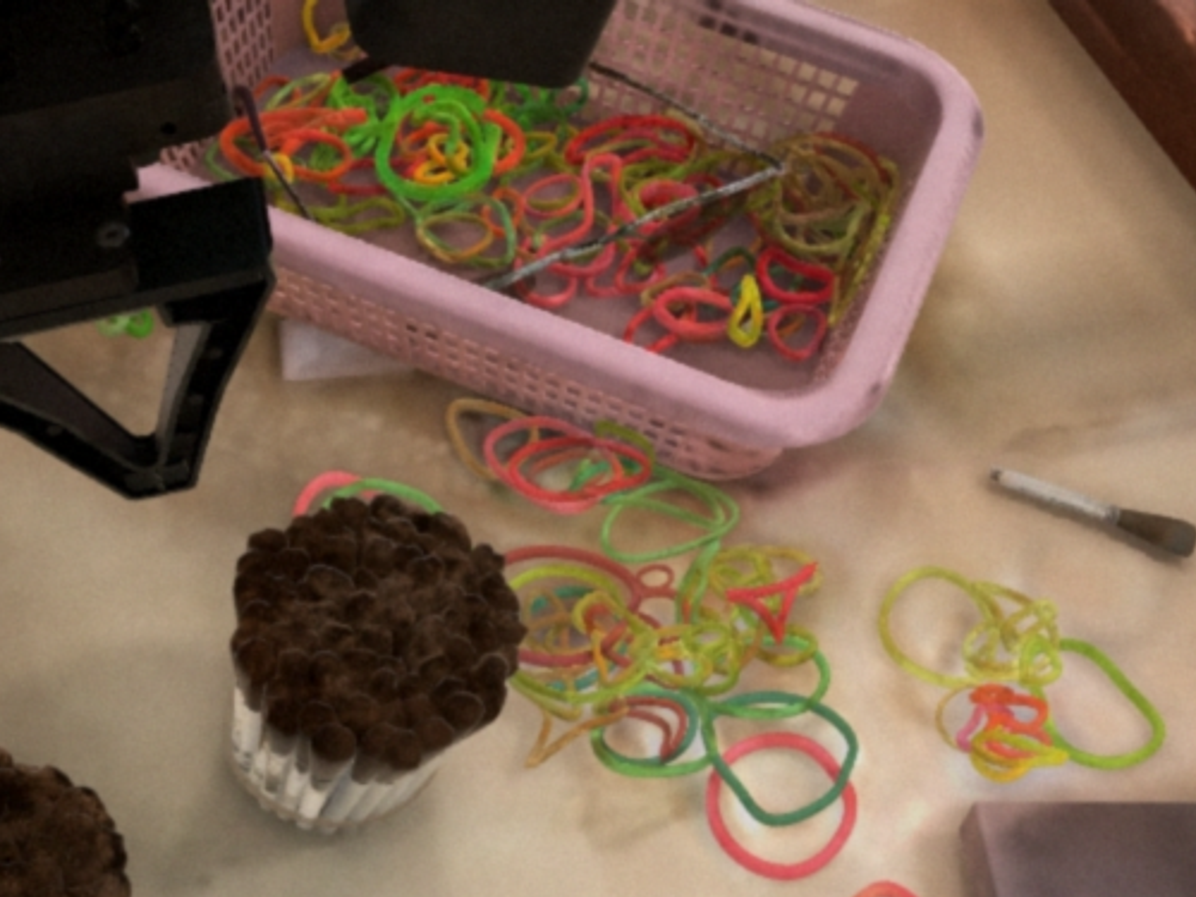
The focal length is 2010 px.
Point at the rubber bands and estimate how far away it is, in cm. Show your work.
Location: (996, 725)
Opposite edges: (977, 682), (1018, 778)
Size in the image = sqrt((1018 - 977)^2 + (778 - 682)^2) = 104 px
Actual size ≈ 2.7 cm
Distance from the camera = focal length * actual size / size in the image = 2010 * 2.7 / 104 = 52.2 cm
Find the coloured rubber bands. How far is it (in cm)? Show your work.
Location: (553, 673)
Opposite edges: (526, 664), (822, 653)
Size in the image = sqrt((822 - 526)^2 + (664 - 653)^2) = 296 px
Actual size ≈ 7.6 cm
Distance from the camera = focal length * actual size / size in the image = 2010 * 7.6 / 296 = 51.6 cm
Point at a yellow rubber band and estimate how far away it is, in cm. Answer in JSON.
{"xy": [941, 680], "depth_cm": 50.4}
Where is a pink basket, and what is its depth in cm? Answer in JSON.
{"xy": [699, 422], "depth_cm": 48.1}
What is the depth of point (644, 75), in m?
0.605
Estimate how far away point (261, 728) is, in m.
0.436
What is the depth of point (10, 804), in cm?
39.4
